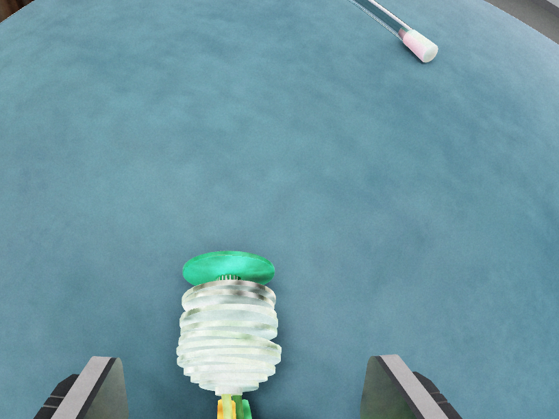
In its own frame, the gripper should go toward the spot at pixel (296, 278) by 2.6 cm right and 0.5 cm up.
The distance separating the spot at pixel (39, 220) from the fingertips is 15.2 cm.
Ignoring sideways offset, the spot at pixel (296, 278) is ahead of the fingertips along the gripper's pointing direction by 8.5 cm.
